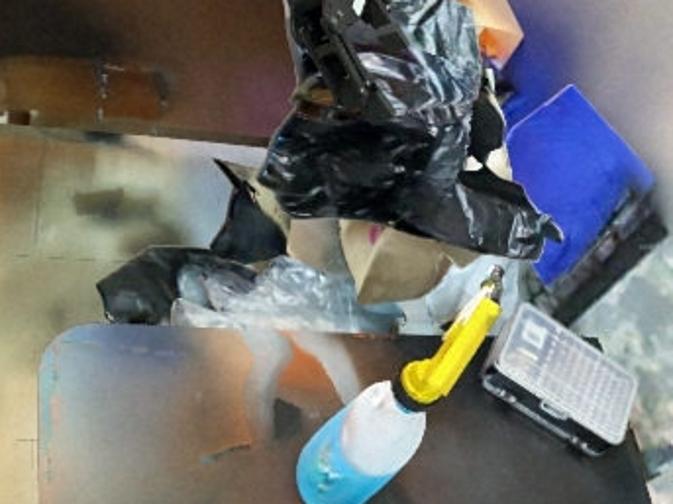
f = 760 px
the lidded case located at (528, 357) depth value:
27.8 inches
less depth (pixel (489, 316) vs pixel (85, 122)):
pixel (489, 316)
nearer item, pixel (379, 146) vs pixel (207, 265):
pixel (379, 146)
